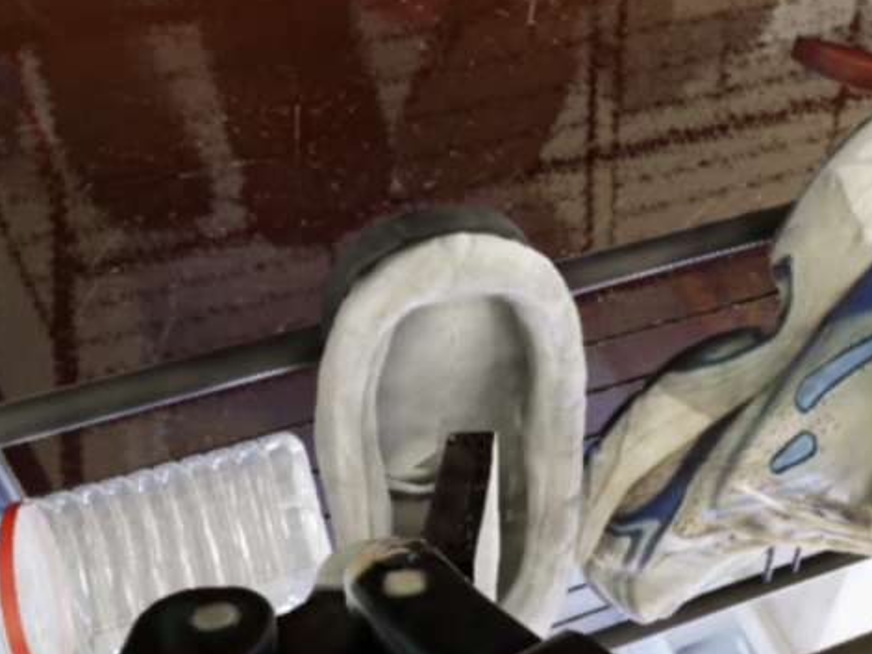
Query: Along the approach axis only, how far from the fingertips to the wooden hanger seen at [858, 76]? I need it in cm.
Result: 29.0 centimetres
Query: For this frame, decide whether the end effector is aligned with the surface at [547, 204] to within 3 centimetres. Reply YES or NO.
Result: NO
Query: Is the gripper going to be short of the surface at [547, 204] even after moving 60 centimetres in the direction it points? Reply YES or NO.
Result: NO
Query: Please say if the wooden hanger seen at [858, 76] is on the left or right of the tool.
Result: Right
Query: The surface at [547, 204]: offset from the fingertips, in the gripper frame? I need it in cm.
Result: 3.9 centimetres to the left, 4.4 centimetres down, 38.9 centimetres forward
